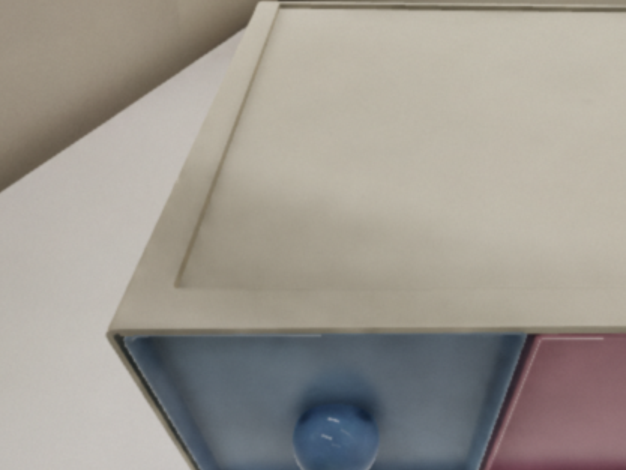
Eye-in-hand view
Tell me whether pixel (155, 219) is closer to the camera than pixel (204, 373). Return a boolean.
False
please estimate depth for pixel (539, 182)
11.8 cm
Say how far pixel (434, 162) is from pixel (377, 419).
6.6 cm
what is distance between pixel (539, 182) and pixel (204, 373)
9.0 cm
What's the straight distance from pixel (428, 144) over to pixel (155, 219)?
28.3 cm
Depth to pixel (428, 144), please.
13.4 cm
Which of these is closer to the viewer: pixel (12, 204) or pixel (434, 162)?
Pixel (434, 162)
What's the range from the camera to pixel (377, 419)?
11.7 cm
